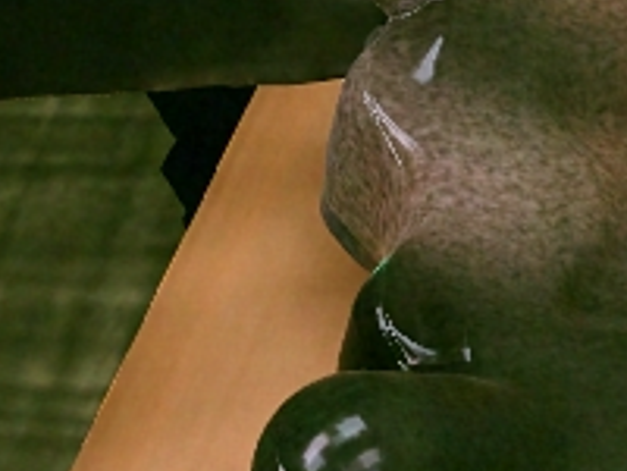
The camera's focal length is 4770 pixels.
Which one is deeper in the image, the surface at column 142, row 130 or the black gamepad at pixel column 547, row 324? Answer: surface at column 142, row 130
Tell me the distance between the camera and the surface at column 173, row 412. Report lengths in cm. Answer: 82.8
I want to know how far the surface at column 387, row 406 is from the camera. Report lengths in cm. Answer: 71.0
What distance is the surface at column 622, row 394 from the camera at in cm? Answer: 73.8
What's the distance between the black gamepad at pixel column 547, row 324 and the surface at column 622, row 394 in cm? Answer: 1.7
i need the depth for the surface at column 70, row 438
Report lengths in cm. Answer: 148.0
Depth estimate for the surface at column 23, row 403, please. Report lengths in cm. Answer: 149.6
